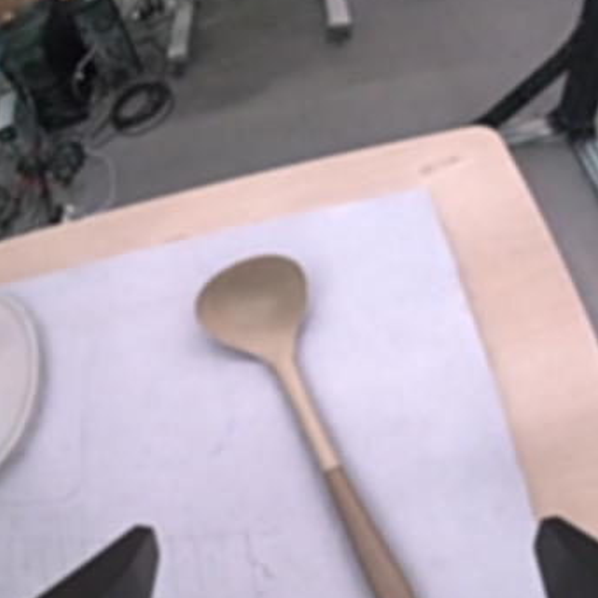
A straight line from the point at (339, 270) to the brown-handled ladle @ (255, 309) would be 7.7 cm long.
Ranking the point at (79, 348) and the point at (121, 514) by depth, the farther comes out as the point at (79, 348).
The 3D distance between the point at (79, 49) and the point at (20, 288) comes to 153.4 cm.
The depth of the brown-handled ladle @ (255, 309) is 41.4 cm.
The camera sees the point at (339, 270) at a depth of 42.5 cm.
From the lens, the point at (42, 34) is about 133.1 cm away.
